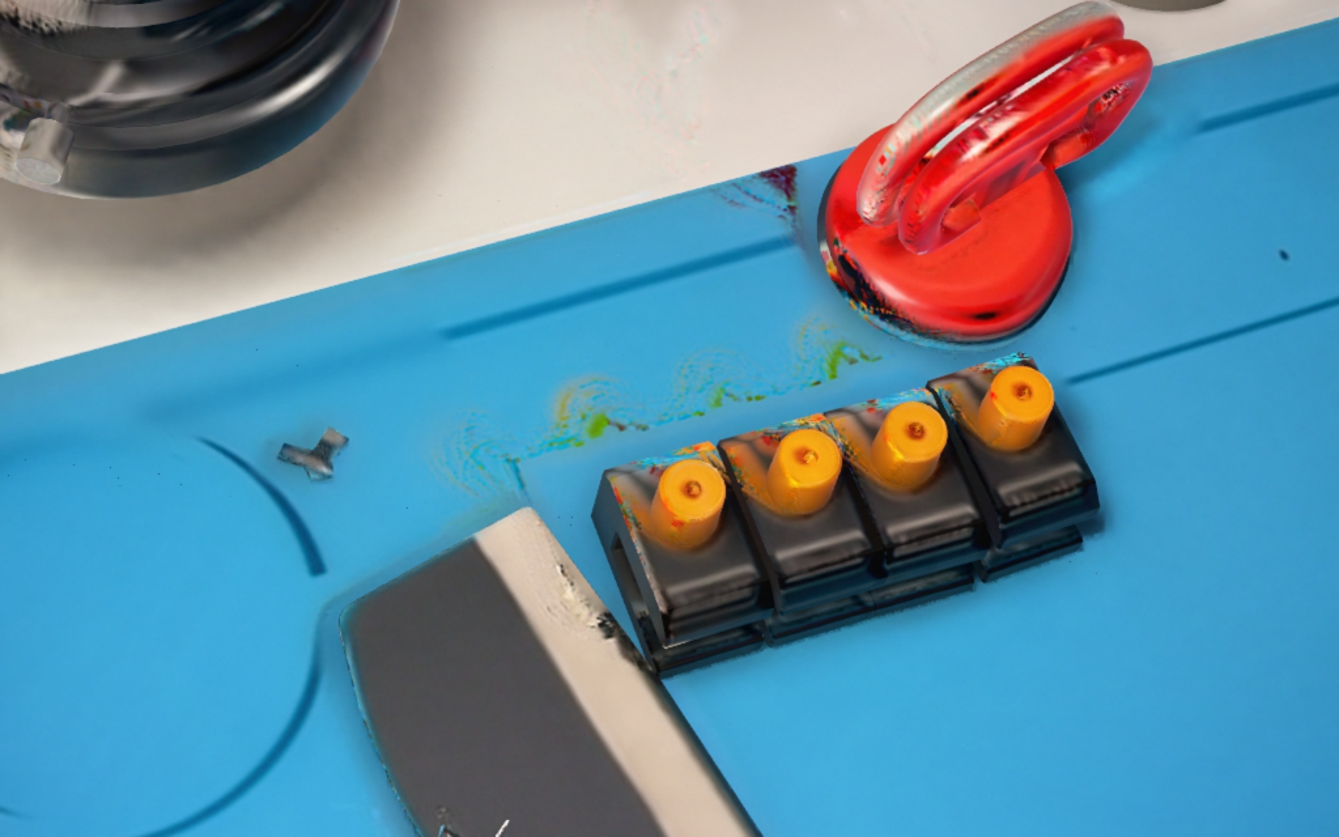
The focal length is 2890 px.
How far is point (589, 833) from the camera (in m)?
0.551
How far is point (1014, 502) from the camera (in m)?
0.573
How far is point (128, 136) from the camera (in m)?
0.490
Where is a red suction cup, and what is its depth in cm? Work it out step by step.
Location: (939, 194)
Endpoints: (852, 307), (1148, 83)
Span in the image = sqrt((1148 - 852)^2 + (307 - 83)^2) = 371 px
Real span: about 7.8 cm
Distance = focal length * real span / span in the image = 2890 * 7.8 / 371 = 60.8 cm
